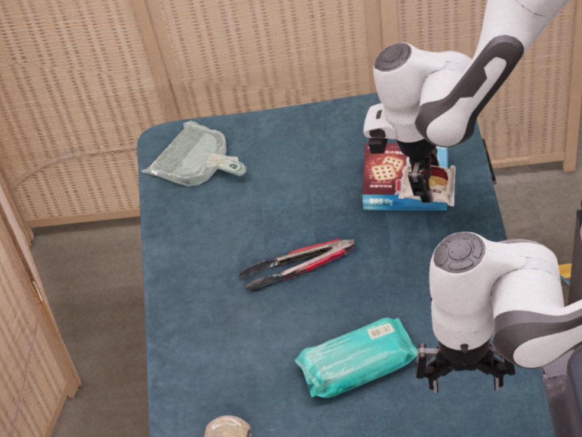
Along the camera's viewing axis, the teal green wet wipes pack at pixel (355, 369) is 2.45 metres out.
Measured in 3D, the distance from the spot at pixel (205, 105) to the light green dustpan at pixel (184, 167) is 0.60 metres.
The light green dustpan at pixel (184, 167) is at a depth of 2.82 metres.
